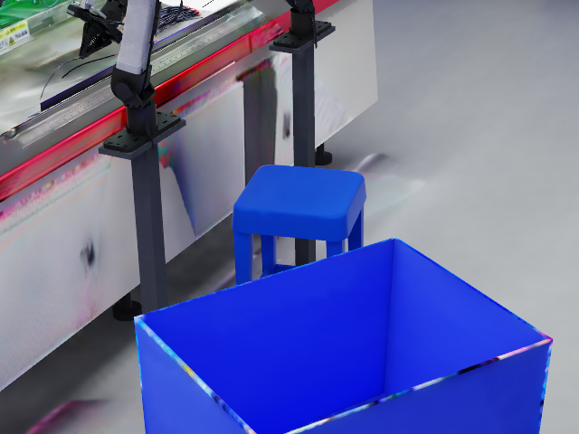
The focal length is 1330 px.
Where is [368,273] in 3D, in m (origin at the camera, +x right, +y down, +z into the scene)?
(0.143, 0.102, 2.402)

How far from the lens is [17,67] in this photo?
318.4 centimetres

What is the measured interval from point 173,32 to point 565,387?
52.78 inches

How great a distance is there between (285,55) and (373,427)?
6.654ft

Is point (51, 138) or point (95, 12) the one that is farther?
point (95, 12)

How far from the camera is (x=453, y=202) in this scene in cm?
418.5

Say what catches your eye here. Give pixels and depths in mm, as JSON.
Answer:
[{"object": "blue stool", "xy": [321, 211], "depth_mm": 3091}]

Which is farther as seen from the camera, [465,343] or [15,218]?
[15,218]

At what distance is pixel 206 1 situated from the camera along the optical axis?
3689 millimetres

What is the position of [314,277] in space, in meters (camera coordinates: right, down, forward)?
(0.044, 0.106, 2.334)

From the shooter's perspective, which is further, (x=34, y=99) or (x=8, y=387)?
(x=8, y=387)

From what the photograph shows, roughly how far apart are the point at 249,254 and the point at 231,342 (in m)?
0.89

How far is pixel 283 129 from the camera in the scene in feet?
12.68

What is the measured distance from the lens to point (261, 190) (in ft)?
10.50

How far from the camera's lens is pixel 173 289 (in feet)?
12.18

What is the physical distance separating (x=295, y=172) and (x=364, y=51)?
1092mm

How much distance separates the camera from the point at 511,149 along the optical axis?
456.0cm

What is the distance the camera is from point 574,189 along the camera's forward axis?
4.26 m
